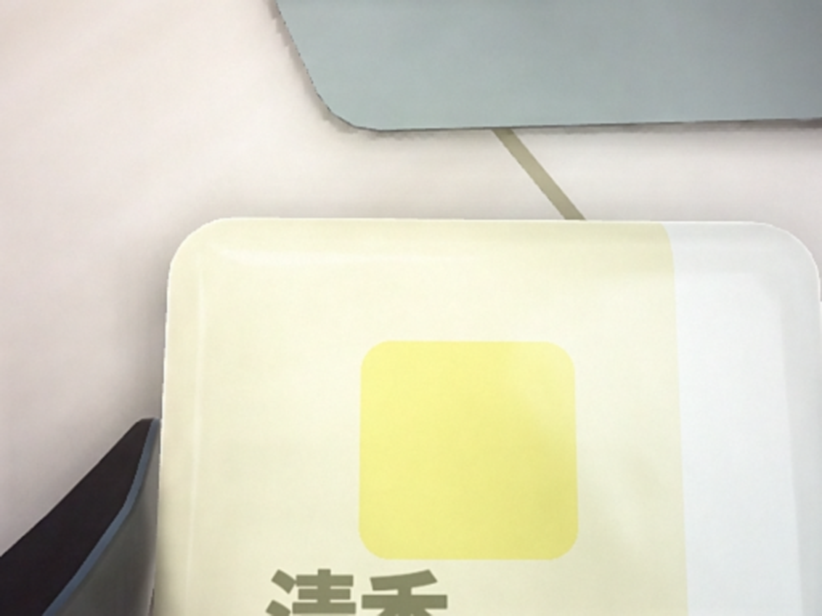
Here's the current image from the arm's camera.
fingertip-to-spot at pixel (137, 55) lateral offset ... 0.05 m left
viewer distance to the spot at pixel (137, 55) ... 0.12 m
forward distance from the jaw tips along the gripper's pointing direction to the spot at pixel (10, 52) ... 0.04 m
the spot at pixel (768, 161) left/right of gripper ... Right
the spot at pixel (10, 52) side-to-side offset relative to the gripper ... 0.07 m left
